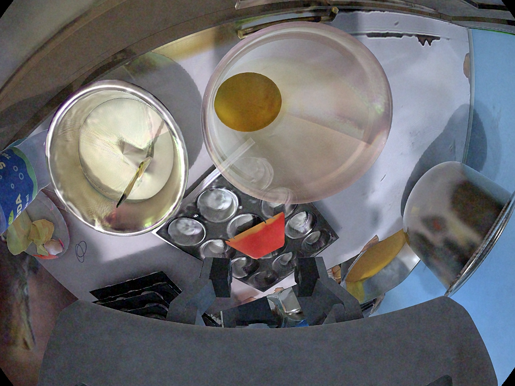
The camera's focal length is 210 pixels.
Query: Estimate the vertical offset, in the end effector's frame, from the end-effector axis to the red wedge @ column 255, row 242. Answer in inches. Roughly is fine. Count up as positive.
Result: -8
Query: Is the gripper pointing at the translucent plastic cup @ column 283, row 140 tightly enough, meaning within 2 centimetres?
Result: Nope
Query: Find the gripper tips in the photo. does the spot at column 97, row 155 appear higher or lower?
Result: Higher
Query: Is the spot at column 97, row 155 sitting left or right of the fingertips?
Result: left
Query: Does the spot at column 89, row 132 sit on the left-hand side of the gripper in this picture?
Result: Yep
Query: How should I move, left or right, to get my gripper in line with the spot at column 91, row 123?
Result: left
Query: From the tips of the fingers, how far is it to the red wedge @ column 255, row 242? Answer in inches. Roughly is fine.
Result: 13
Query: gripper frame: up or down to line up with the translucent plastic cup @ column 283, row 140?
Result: up
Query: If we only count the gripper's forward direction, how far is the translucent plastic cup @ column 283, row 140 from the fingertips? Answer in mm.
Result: 166
